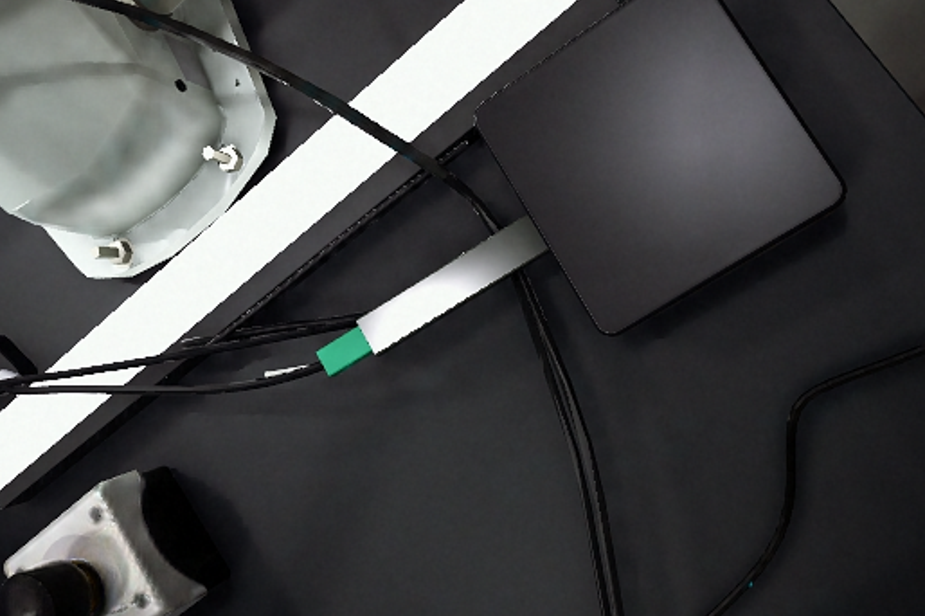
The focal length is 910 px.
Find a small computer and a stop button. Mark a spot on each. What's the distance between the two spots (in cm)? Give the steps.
Small computer: pixel (702, 175), depth: about 36.3 cm
Stop button: pixel (72, 575), depth: about 43.6 cm
Offset in the image plane: about 33.7 cm
Depth offset = 43.6 - 36.3 = 7.3 cm
Straight-line distance = sqrt(offset in the image plane^2 + depth offset^2) = sqrt(33.7^2 + 7.3^2) = 34.5 cm
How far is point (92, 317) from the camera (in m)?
0.50
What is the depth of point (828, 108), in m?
0.40
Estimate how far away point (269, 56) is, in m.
0.47
